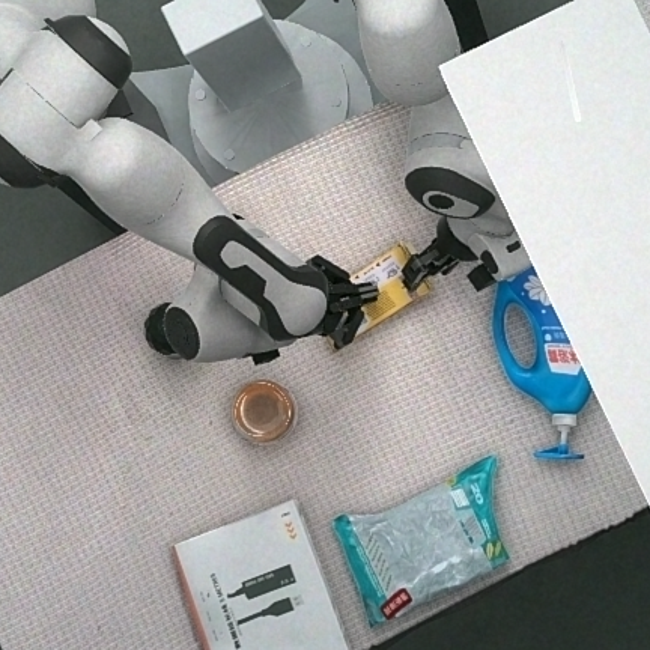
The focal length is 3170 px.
1. Can I get the width of the clear plastic jar located at column 258, row 405?
0.1 metres
2. camera to the clear plastic jar located at column 258, row 405 distance pls
4.1 metres
